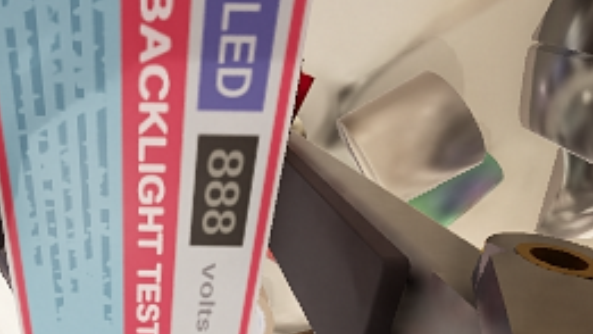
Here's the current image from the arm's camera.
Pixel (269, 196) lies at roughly 9.1 cm from the camera.
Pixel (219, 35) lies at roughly 7.7 cm from the camera.
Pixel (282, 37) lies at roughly 8.0 cm from the camera.
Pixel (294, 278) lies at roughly 8.0 cm from the camera.
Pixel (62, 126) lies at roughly 7.3 cm from the camera.
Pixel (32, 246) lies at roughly 7.9 cm from the camera.
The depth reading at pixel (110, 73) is 7.3 cm.
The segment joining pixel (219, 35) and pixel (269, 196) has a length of 3.2 cm.
